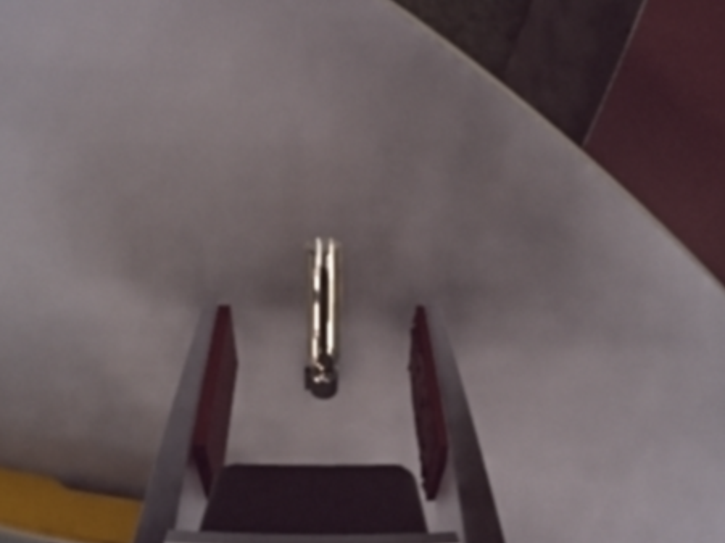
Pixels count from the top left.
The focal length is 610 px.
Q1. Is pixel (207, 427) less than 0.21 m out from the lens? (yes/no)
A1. Yes.

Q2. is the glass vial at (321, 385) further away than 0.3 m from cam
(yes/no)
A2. No.

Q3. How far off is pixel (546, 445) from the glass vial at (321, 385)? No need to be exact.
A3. 0.08 m.

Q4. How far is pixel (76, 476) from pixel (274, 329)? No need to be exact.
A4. 0.11 m.

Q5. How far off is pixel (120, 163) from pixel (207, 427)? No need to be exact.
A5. 0.07 m.

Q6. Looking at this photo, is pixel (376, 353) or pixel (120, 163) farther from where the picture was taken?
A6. Pixel (376, 353).

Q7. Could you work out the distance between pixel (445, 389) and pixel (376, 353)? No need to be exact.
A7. 0.05 m.

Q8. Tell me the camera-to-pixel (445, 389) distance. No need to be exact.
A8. 0.13 m.

